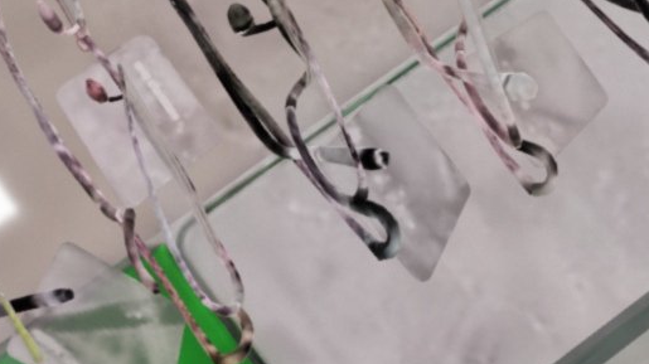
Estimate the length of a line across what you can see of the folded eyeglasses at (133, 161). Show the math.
Actual size ≈ 3.1 cm
Endpoints: (86, 193), (206, 113)
Apparent size = √((206 - 86)² + (193 - 113)²) = 144 px
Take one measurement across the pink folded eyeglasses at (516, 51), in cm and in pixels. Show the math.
Actual size ≈ 2.8 cm
Endpoints: (460, 98), (555, 20)
Apparent size = √((555 - 460)² + (98 - 20)²) = 123 px
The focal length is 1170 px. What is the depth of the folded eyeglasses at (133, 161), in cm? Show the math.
Distance from the camera = focal length × actual size / apparent size = 1170 × 3.1 / 144 = 25.2 cm
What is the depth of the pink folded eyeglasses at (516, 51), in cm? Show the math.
Distance from the camera = focal length × actual size / apparent size = 1170 × 2.8 / 123 = 26.6 cm
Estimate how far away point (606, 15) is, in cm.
25.7
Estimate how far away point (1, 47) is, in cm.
25.6
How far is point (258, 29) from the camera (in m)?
0.249
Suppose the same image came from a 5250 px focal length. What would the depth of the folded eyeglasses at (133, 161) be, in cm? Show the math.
Distance from the camera = focal length × actual size / apparent size = 5250 × 3.1 / 144 = 113.0 cm
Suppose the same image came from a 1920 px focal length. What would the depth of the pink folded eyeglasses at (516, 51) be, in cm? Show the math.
Distance from the camera = focal length × actual size / apparent size = 1920 × 2.8 / 123 = 43.7 cm
